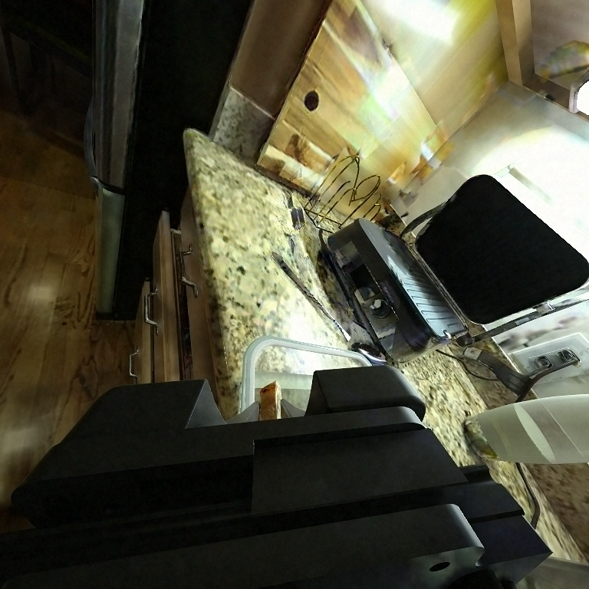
**Shift needed to aim at the metal utensil at (277, 259), excluding any forward motion?
1. 1.8 cm to the right; 3.7 cm down
2. 1.8 cm to the right; 3.7 cm up**
2.

**Distance of the bottle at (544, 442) from the gripper fingertips?
1. 13.4 cm
2. 24.6 cm
3. 44.9 cm**
3.

**Along the approach axis only, how far from the fingertips to the metal utensil at (277, 259)?
1. 5.1 cm
2. 24.2 cm
3. 11.1 cm**
2.

